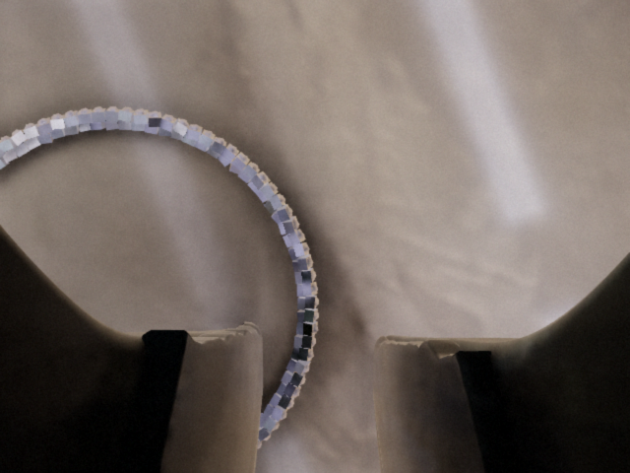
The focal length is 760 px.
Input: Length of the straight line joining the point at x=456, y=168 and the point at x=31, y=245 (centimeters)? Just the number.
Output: 7.3
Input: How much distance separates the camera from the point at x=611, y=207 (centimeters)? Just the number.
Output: 13.1
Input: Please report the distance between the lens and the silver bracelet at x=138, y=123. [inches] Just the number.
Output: 4.8
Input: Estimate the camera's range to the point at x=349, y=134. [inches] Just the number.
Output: 5.1
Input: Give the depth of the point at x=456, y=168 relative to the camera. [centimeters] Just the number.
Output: 12.9
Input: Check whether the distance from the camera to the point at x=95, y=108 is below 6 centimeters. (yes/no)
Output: no
